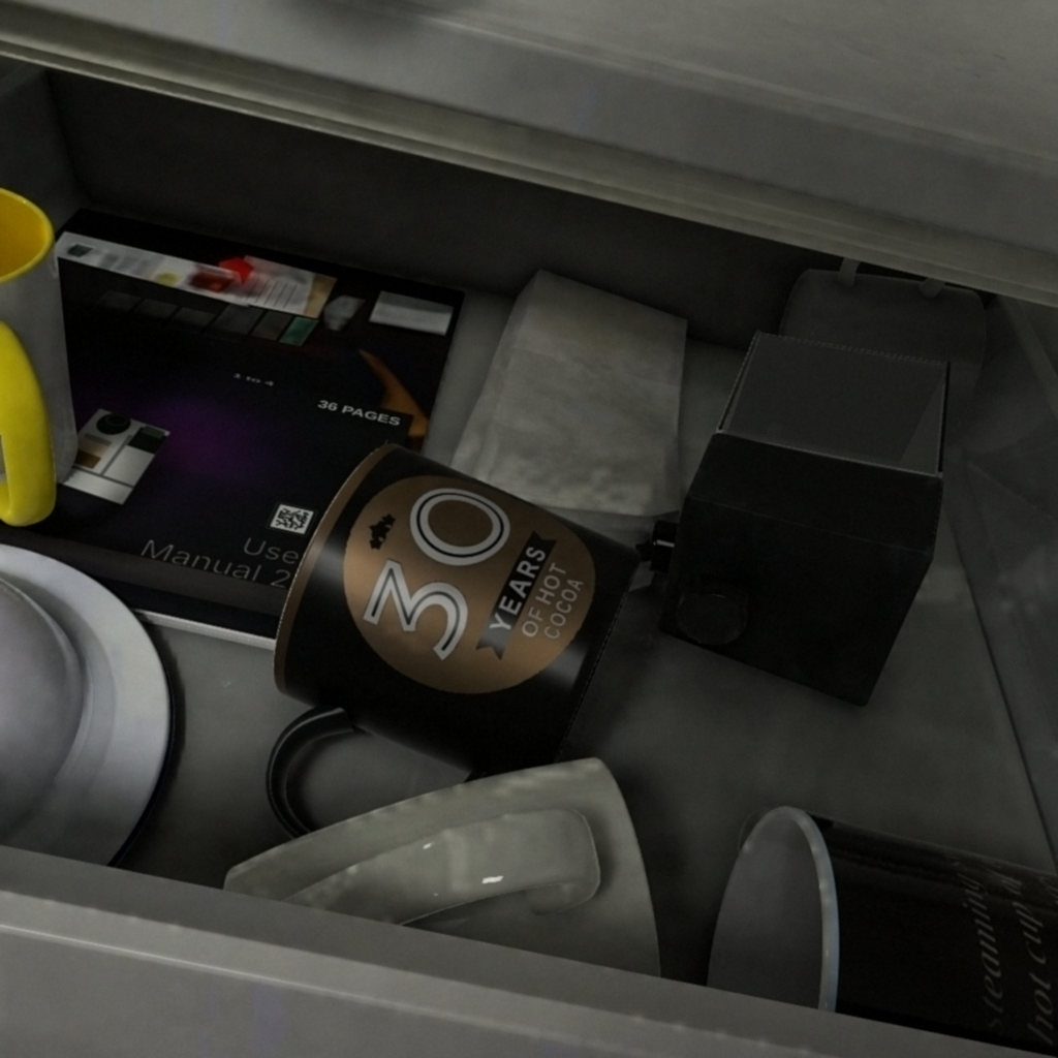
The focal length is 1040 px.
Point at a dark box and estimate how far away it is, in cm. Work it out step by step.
Pixel: (891, 399)
Opposite edges: (737, 378), (946, 420)
Apparent size = √((946 - 737)² + (420 - 378)²) = 213 px
Actual size ≈ 8.5 cm
Depth = focal length × actual size / apparent size = 1040 × 8.5 / 213 = 41.5 cm
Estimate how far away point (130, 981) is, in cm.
16.1
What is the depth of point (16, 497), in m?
0.346
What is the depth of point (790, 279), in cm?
56.9
